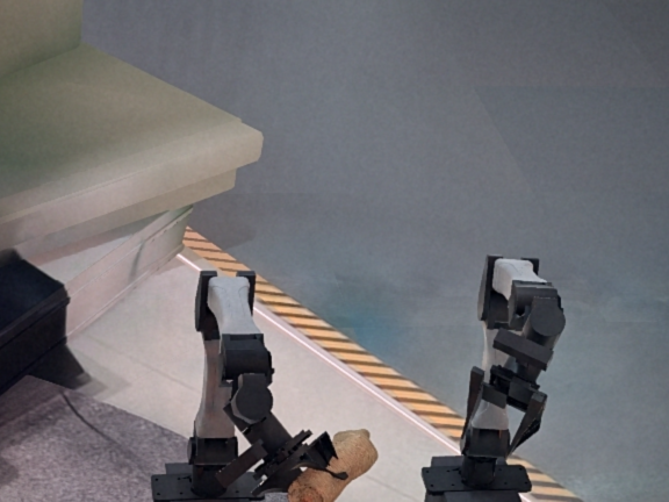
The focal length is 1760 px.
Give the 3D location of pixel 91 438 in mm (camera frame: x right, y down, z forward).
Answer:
(-526, 405, 3805)

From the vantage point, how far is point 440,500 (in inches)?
126.99

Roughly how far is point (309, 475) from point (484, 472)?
0.621m

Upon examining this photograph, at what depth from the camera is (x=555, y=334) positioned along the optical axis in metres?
2.702

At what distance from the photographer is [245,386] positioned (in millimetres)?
2617

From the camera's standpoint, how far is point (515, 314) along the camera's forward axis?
279.5cm

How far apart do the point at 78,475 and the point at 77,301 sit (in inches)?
20.57

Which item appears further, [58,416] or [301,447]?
[58,416]

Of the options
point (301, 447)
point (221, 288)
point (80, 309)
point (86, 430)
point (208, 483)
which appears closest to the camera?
point (301, 447)

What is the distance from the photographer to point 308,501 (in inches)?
105.66

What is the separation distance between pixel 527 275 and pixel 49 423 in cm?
136.7

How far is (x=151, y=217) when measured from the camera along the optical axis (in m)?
4.247

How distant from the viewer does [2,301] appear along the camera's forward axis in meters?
3.880

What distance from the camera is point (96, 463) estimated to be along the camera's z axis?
3739 millimetres

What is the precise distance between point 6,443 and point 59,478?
0.526ft

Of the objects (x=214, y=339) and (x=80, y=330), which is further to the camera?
(x=80, y=330)

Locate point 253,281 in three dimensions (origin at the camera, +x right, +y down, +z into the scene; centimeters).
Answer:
(-13.3, 5.1, 290.1)
